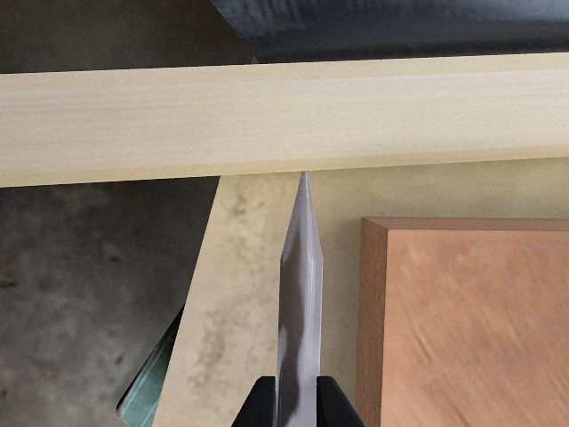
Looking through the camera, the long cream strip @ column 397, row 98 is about 130 millimetres away.
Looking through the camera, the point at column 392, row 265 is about 135 millimetres away.
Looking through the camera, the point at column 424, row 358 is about 138 millimetres away.
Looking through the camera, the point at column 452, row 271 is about 137 millimetres away.
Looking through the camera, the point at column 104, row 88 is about 117 millimetres away.
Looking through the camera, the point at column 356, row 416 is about 86 millimetres away.
